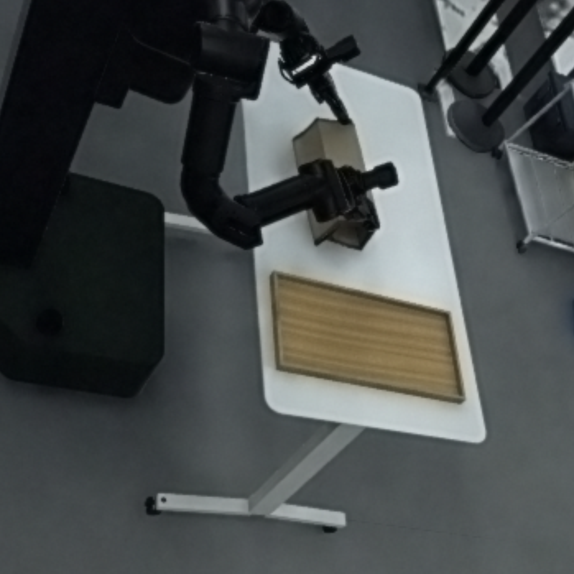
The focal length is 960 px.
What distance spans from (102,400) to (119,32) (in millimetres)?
1199

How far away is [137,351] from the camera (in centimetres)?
258.9

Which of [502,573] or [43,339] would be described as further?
[502,573]

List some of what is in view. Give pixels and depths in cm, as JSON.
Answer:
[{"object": "wooden tray", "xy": [352, 328], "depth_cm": 231.0}, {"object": "rack", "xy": [540, 226], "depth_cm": 416.8}]

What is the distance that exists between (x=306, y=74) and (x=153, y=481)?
3.931 feet

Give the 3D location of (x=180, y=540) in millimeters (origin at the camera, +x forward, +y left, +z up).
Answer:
(2670, 305, -718)

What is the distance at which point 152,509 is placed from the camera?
264.4cm

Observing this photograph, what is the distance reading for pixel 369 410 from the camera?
2.20 meters

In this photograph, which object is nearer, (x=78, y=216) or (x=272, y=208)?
(x=272, y=208)

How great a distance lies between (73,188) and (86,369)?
555 mm

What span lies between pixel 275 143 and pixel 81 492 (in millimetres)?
1081

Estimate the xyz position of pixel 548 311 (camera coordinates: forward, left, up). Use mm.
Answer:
(4003, -1093, -105)

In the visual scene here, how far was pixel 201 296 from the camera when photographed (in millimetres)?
3216

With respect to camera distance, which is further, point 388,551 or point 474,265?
point 474,265

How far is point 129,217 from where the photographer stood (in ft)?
9.33

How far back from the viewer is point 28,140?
7.274 ft

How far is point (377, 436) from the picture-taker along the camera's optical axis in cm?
320.8

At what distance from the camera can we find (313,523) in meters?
2.90
